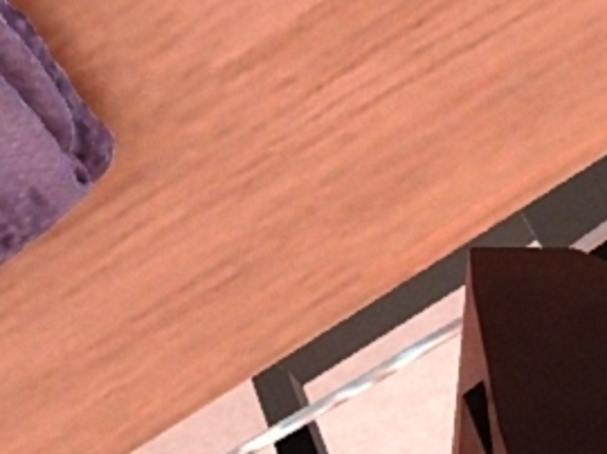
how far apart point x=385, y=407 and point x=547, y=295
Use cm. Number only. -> 129.5
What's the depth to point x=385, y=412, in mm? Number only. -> 1377
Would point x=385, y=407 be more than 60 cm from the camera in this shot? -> yep
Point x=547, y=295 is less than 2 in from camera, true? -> nope
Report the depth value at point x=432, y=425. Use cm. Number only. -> 140.3
